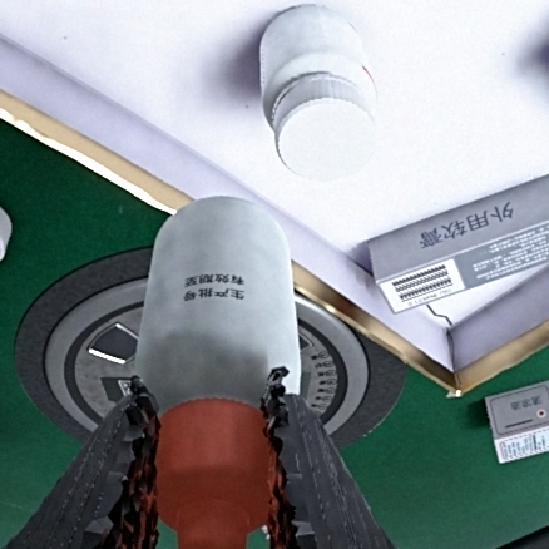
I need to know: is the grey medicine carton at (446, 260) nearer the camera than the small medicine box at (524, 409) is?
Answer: yes
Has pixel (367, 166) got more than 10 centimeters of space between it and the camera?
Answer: yes
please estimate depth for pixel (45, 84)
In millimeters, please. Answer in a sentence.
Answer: The distance from the camera to pixel (45, 84) is 220 millimeters.
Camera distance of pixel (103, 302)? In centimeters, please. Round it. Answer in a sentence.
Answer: Pixel (103, 302) has a depth from the camera of 32 centimeters.
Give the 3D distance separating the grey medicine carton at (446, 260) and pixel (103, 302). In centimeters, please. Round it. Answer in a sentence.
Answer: The vector from the grey medicine carton at (446, 260) to pixel (103, 302) has a length of 17 centimeters.
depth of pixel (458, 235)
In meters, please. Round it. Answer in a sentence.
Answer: From the lens, pixel (458, 235) is about 0.27 meters away.
